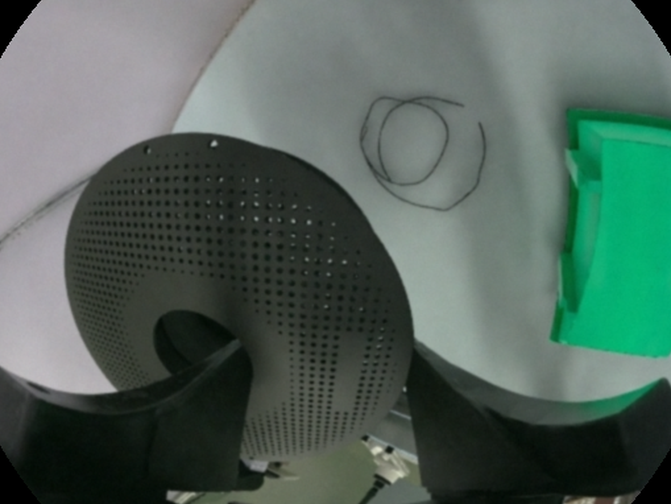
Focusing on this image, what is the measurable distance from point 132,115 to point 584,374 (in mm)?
865

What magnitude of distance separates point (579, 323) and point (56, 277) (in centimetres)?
98.5

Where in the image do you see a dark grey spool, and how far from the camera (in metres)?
[129,331], 0.107 metres

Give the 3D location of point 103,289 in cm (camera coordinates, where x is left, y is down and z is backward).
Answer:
(11.9, 1.9, -10.0)

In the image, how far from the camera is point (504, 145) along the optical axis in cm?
17.3

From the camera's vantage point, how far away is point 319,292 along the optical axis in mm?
99

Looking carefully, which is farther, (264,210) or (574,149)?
(574,149)

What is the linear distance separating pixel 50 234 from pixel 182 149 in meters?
0.80

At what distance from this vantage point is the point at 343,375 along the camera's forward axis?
0.11 meters

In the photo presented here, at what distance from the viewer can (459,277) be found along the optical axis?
0.889ft

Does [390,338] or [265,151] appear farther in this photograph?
[390,338]

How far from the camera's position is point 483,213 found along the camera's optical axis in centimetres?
21.7

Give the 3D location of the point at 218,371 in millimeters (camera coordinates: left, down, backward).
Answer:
(41, 42, -82)

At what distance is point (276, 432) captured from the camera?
128mm

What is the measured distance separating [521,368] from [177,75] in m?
0.72

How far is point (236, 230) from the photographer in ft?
0.30

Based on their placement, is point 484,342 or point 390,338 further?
point 484,342

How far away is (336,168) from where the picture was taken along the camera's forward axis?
30.1cm
